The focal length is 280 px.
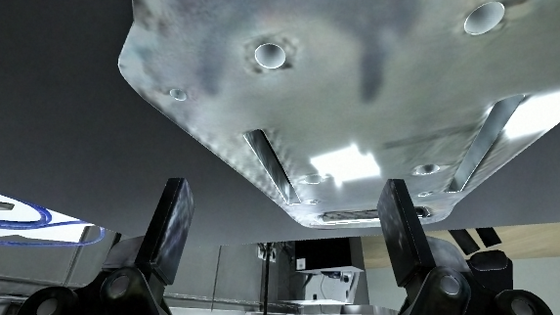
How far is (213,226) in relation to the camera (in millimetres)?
345

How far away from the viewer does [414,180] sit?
0.179 m

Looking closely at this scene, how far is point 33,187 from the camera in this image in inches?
10.15

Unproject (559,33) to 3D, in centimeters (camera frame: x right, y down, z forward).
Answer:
(9.0, -4.0, 8.6)

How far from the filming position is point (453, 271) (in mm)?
86

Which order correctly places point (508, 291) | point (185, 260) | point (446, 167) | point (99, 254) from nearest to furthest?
1. point (508, 291)
2. point (446, 167)
3. point (99, 254)
4. point (185, 260)

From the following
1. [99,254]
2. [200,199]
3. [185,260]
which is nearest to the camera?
[200,199]

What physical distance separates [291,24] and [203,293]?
6.346 ft

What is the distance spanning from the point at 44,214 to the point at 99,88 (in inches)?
13.59

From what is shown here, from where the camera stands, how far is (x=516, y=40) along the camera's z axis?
0.089 metres

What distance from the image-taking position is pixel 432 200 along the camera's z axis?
0.673ft

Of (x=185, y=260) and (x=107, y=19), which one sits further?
(x=185, y=260)

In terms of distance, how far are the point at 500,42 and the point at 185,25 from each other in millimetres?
104

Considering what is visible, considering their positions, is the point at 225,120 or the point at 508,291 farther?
the point at 225,120

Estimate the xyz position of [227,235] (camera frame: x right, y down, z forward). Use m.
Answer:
(-0.071, 0.104, 0.377)

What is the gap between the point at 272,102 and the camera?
0.120 meters

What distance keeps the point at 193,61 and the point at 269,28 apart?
0.104 ft

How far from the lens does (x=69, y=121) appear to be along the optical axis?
0.169m

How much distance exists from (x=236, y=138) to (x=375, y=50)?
0.260 feet

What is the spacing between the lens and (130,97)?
0.487ft

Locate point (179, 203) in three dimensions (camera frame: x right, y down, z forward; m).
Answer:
(-0.040, 0.018, 0.112)

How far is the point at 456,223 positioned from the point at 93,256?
146.1cm

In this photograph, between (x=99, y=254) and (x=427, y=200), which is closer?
(x=427, y=200)
